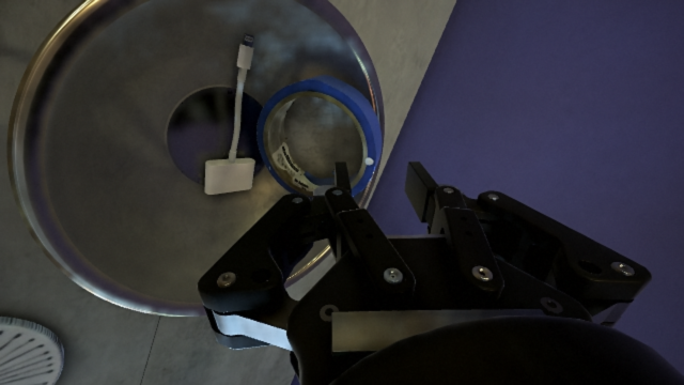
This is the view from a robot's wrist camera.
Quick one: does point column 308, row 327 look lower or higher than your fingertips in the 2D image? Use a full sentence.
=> Point column 308, row 327 is lower in the 2D image.
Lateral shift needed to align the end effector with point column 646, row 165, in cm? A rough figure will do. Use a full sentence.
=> For the fingers to line up with point column 646, row 165, the hand should shift 22 cm right.
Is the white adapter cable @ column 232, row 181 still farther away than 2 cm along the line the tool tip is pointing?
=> Yes
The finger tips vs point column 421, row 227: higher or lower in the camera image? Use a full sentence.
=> In the camera image, the finger tips appear higher than point column 421, row 227.
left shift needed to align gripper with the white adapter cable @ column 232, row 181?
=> Yes
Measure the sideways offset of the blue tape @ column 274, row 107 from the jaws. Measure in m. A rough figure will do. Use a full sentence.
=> To be in line with the blue tape @ column 274, row 107, the fingertips should slide 0.07 m left.
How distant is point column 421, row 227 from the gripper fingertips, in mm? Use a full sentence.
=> Point column 421, row 227 is located 189 mm from the end effector's fingertips.
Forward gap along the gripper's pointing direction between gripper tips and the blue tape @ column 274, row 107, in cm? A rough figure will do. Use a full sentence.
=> The forward offset of the blue tape @ column 274, row 107 from the gripper's fingertips along the gripper's axis is 4 cm.
